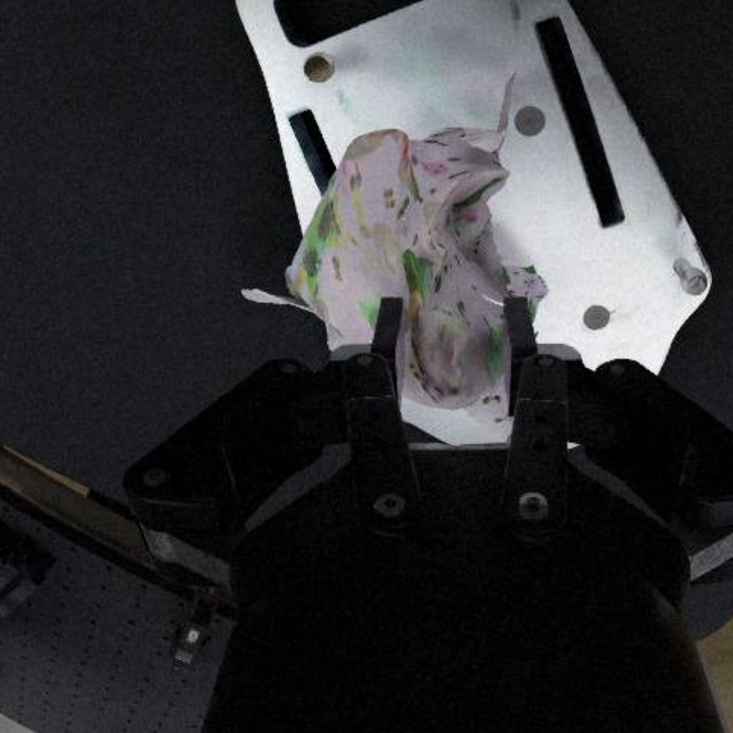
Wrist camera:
Going by depth from the camera, is point (458, 339) the nearer one relative to point (244, 422)?
a) Yes
b) No
b) No
Who's closer to the camera, point (534, 426) or point (355, 183)?
a) point (355, 183)
b) point (534, 426)
b) point (534, 426)
i need the depth for point (604, 499)
a) 77 mm
b) 120 mm
b) 120 mm
